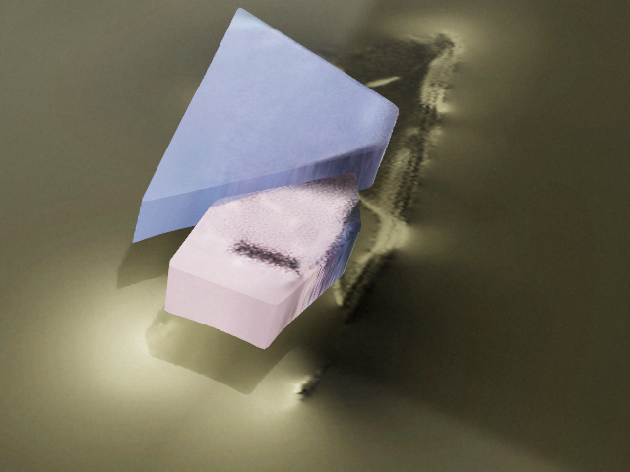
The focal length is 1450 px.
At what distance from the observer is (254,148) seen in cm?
100.9

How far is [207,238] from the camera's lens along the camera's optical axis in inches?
36.16

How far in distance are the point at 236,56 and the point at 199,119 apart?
0.357ft

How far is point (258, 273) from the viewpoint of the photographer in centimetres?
88.6

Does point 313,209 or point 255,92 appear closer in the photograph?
point 313,209

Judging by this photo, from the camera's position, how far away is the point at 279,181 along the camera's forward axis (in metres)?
0.983

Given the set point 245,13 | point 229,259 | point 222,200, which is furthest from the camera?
point 245,13

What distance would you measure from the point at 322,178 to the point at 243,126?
83 millimetres

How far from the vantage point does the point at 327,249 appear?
915 millimetres

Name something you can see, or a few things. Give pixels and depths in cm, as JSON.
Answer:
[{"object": "pale pink block", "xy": [279, 256], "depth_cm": 90.5}]

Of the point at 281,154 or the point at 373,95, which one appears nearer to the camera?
the point at 281,154

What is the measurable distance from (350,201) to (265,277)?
111mm

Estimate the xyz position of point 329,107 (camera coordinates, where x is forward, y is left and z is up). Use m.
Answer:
(1.062, -0.010, 0.094)

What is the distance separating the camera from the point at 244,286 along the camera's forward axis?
873mm

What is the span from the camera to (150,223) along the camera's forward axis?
0.947m

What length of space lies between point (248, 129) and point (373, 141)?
8.9 cm

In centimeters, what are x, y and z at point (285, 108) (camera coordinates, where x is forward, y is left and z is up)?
(106.0, 2.1, 9.3)

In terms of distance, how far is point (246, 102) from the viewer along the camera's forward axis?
1.067 metres
